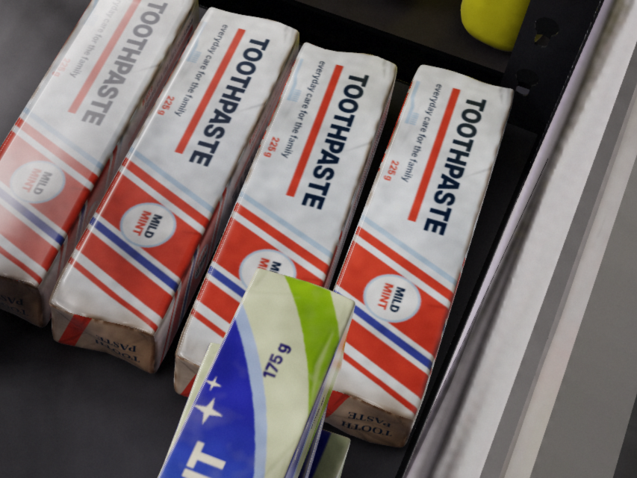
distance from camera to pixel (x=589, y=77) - 25.2 inches
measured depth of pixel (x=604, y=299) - 8.9 inches
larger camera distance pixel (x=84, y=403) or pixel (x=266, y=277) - Pixel (x=84, y=403)
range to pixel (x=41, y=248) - 20.1 inches
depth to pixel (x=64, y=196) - 20.8 inches
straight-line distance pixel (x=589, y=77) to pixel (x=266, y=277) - 13.1 inches
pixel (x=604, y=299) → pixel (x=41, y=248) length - 13.3 inches
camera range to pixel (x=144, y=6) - 23.7 inches
